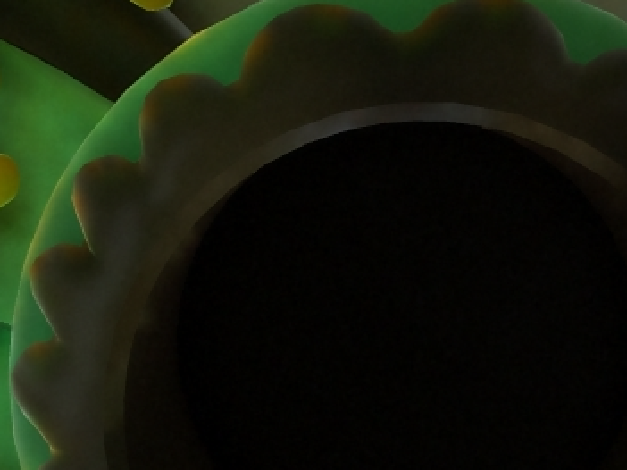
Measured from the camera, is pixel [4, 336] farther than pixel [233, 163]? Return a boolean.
True
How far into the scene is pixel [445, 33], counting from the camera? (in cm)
16.1 centimeters
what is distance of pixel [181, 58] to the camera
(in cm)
17.4 centimeters
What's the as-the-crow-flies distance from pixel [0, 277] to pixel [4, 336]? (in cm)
1.2 centimeters
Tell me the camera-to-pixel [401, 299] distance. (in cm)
21.0 centimeters
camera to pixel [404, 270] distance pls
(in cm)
21.0 centimeters
